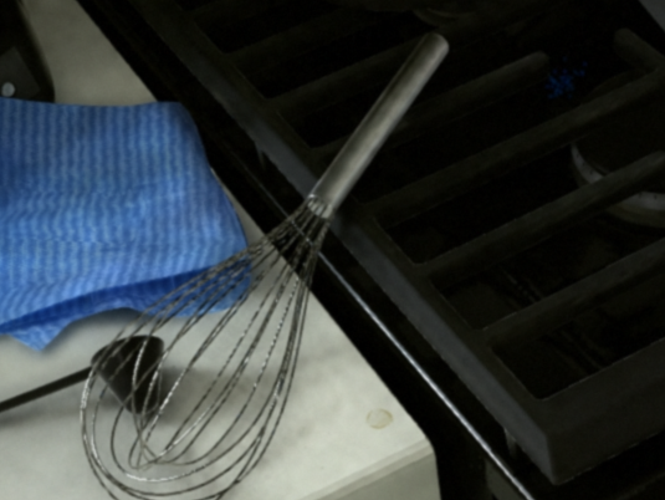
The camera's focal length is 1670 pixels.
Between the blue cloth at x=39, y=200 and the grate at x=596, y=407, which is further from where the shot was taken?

blue cloth

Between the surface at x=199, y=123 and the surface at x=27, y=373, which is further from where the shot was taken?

surface at x=199, y=123

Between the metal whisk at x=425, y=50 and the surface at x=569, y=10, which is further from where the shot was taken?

surface at x=569, y=10

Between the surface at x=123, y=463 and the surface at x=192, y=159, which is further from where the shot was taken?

surface at x=192, y=159

